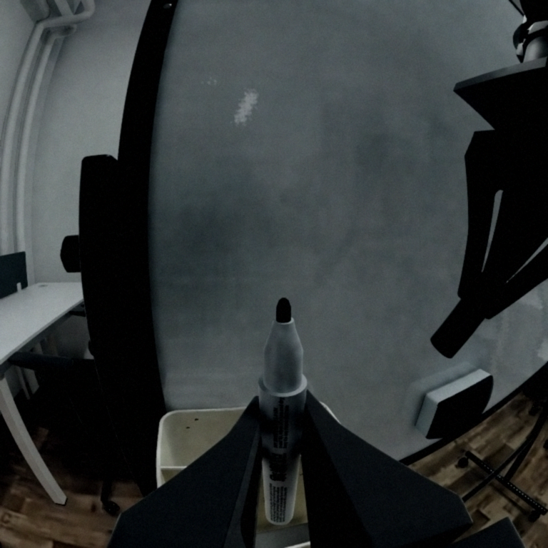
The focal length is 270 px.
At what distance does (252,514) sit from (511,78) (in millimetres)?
186

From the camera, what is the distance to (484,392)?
21.5 centimetres

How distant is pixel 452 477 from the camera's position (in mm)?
858

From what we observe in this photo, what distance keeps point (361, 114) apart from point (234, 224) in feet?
0.397

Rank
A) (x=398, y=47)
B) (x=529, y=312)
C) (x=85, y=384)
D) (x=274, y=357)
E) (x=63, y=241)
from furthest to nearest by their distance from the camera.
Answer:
(x=85, y=384) → (x=529, y=312) → (x=398, y=47) → (x=63, y=241) → (x=274, y=357)

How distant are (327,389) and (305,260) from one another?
0.105 meters

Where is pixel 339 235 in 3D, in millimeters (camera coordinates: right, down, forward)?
(43, -25, 175)

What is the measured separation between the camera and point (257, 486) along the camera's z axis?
7.2cm

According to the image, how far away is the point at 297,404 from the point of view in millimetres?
78

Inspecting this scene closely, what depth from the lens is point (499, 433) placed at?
1043mm

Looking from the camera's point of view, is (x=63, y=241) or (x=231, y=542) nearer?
(x=231, y=542)

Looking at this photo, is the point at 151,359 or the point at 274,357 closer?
the point at 274,357

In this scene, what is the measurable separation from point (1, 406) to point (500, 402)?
1338mm

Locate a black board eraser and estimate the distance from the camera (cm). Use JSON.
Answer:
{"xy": [470, 392], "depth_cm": 21.5}

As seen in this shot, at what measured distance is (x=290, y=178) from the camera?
16.0 cm

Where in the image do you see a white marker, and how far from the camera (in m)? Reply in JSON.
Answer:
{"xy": [282, 406], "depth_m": 0.076}

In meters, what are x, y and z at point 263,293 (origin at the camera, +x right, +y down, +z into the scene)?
(-0.006, 0.012, 0.168)

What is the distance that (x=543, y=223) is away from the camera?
0.065m

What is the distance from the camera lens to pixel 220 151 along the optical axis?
14.5 cm
